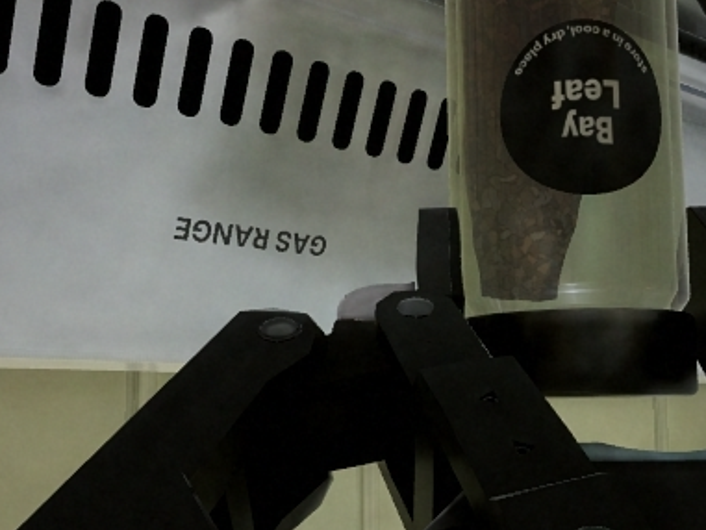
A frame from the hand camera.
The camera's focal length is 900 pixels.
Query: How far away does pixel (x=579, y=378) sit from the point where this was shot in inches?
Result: 5.5
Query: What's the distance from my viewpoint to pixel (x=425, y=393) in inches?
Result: 4.0
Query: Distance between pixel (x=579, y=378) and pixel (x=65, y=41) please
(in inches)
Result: 5.2
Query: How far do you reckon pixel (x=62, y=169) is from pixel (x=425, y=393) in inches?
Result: 5.2
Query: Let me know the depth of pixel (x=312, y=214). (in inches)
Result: 9.6
